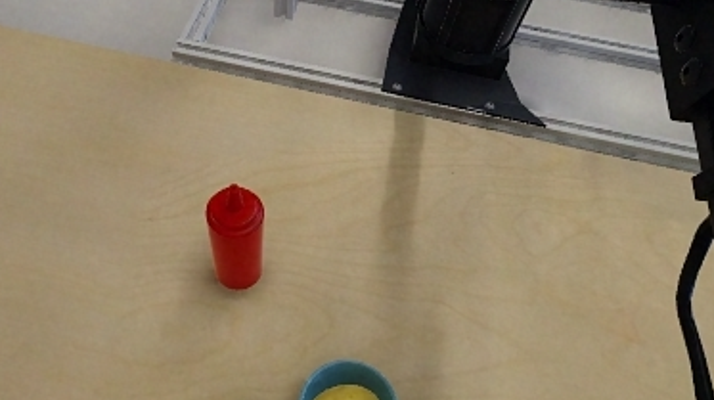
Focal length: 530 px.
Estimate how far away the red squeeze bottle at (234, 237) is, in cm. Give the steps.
Actual size ~ 3.3 cm
Edges: (209, 237), (263, 237)
Apparent size = 263 - 209 = 54 px
Distance from the camera = focal length * actual size / apparent size = 530 * 3.3 / 54 = 32.4 cm
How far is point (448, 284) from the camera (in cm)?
39.4
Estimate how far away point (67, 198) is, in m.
0.41
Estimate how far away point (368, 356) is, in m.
0.36
